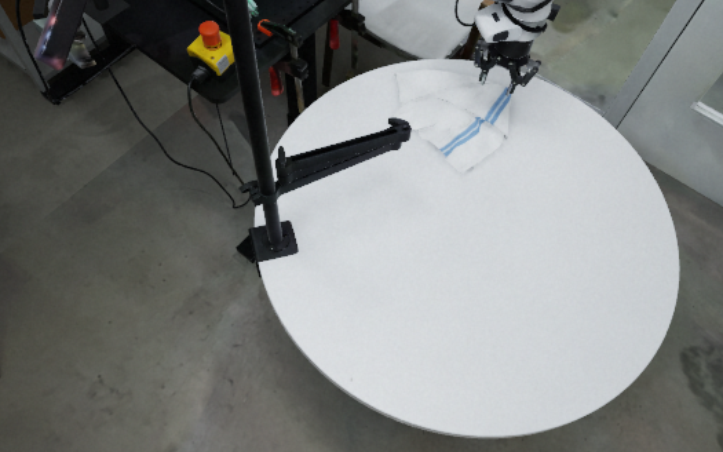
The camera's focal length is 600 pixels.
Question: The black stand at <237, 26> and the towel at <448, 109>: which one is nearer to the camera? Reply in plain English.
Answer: The closer one is the black stand.

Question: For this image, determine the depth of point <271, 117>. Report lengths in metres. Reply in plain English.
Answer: Somewhere near 2.24 m.

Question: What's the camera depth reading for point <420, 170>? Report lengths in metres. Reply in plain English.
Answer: Around 1.30 m.

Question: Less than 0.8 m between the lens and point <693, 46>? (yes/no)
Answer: No.

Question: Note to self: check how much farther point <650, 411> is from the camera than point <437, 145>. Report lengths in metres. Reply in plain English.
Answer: Around 0.45 m deeper.

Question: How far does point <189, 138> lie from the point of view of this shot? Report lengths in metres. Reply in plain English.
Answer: It's about 2.18 m away.

